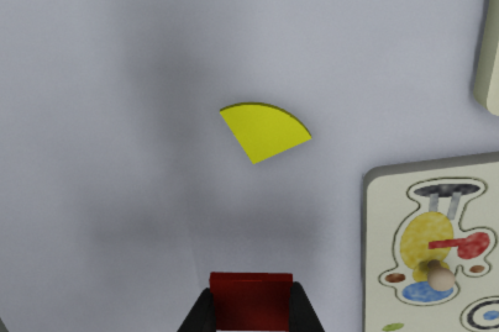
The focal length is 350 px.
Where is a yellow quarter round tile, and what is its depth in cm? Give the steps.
Position in the image: (269, 138)
Endpoints: (236, 137), (290, 113)
Size in the image = sqrt((290 - 236)**2 + (137 - 113)**2) = 59 px
True size ~ 2.2 cm
Distance from the camera = focal length * true size / size in the image = 350 * 2.2 / 59 = 13.1 cm
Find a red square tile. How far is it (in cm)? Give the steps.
Position in the image: (256, 301)
Endpoints: (213, 301), (288, 302)
Size in the image = sqrt((288 - 213)**2 + (302 - 301)**2) = 75 px
True size ~ 2.3 cm
Distance from the camera = focal length * true size / size in the image = 350 * 2.3 / 75 = 10.7 cm
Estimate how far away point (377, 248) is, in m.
0.148
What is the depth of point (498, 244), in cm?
14.5
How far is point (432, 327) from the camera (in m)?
0.172
